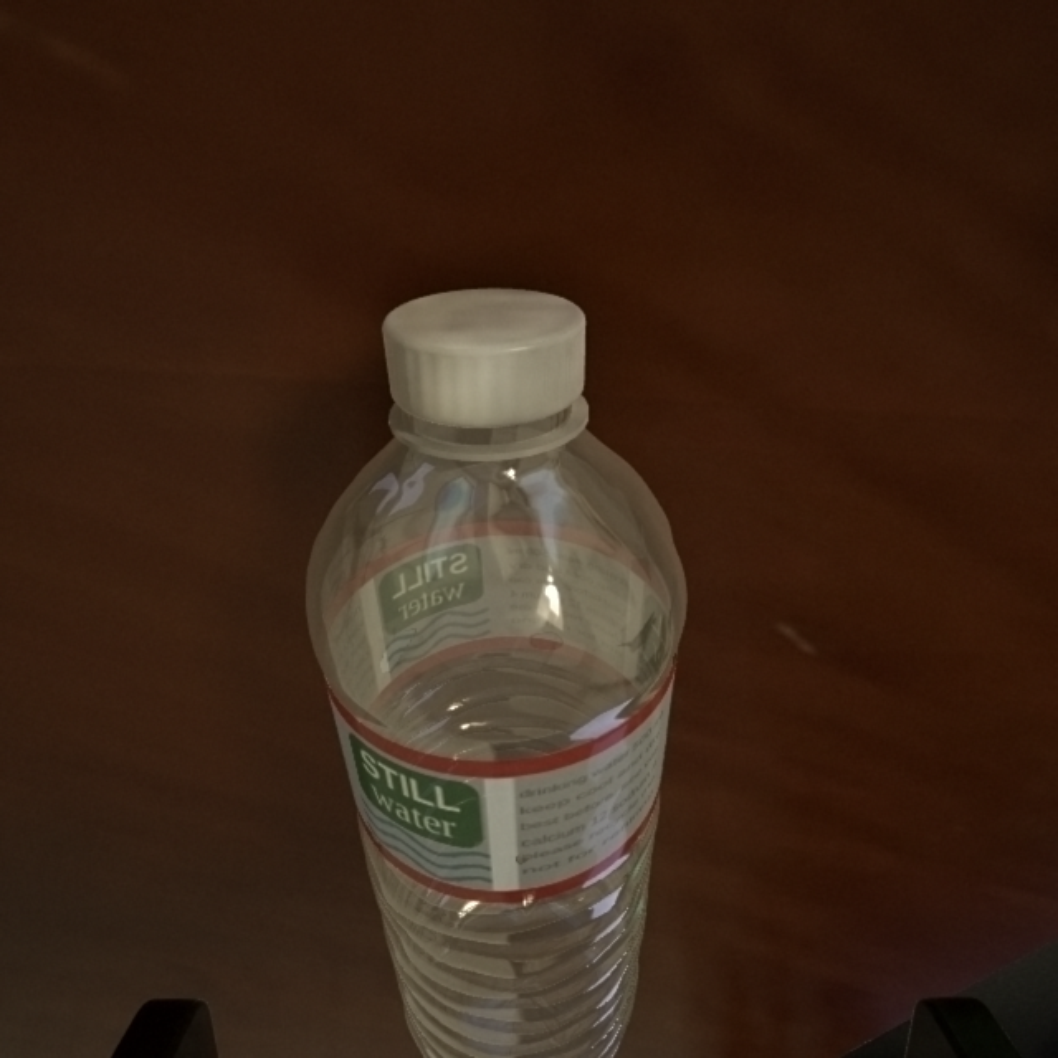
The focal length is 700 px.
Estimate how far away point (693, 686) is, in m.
0.183
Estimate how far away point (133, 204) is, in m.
0.118
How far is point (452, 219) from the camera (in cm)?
12.0
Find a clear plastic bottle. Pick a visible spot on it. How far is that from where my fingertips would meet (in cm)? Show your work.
Where the fingertips would meet: pixel (559, 970), depth ~ 10.0 cm
Clear plastic bottle: pixel (543, 762), depth ~ 10.1 cm
Forward = object depth - fingertip depth = 10.1 - 10.0 = 0.1 cm
Right of the fingertips ~ -0.2 cm
Down from the fingertips ~ -2.9 cm
Total distance = sqrt(forward**2 + right**2 + down**2) = sqrt(0.1**2 + (-0.2)**2 + (-2.9)**2) = 2.9 cm
